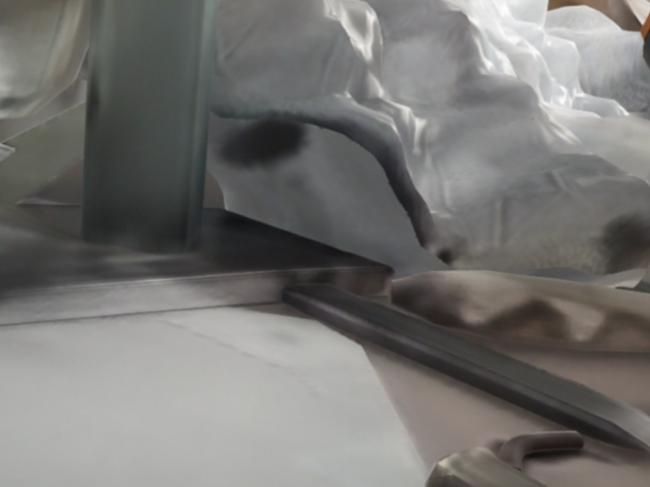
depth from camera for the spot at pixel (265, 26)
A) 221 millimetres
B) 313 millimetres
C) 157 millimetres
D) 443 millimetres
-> B) 313 millimetres
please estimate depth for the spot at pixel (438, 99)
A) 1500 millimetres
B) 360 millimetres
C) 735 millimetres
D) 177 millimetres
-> B) 360 millimetres
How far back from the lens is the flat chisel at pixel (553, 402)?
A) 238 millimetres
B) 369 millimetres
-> A) 238 millimetres
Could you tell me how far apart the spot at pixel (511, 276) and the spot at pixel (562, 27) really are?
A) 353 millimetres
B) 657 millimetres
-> A) 353 millimetres
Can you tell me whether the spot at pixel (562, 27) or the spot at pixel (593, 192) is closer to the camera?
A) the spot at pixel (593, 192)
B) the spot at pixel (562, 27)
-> A) the spot at pixel (593, 192)
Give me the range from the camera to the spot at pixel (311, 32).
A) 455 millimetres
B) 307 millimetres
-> B) 307 millimetres
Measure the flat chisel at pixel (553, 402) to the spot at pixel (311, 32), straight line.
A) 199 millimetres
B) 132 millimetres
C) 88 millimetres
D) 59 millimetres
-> B) 132 millimetres
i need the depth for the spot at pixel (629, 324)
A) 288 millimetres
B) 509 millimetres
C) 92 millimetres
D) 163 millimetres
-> A) 288 millimetres
